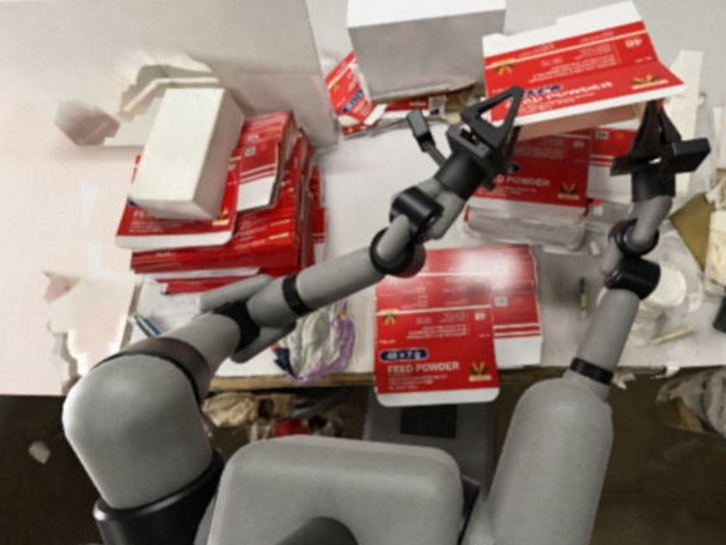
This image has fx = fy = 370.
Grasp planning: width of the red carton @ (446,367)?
About 207 millimeters
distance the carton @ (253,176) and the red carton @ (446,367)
About 514 millimeters
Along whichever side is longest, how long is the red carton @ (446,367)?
About 317 millimeters
